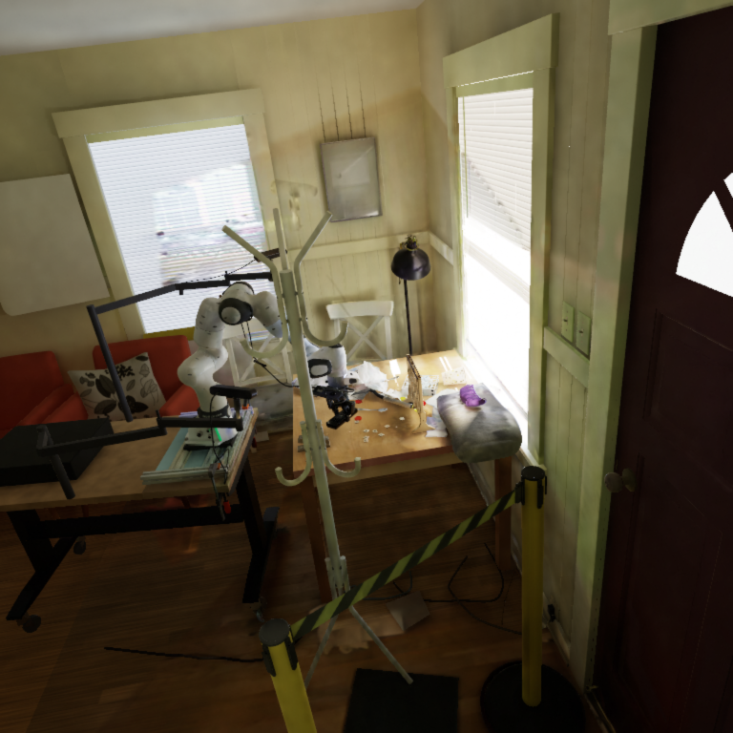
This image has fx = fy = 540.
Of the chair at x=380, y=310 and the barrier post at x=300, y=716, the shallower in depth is the barrier post.
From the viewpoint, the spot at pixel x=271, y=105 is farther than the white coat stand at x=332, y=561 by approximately 1.06 m.
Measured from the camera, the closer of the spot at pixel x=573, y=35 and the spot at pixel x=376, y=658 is the spot at pixel x=573, y=35.
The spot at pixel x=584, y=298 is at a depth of 1.53 m.
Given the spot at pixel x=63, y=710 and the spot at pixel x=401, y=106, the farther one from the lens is the spot at pixel x=401, y=106.
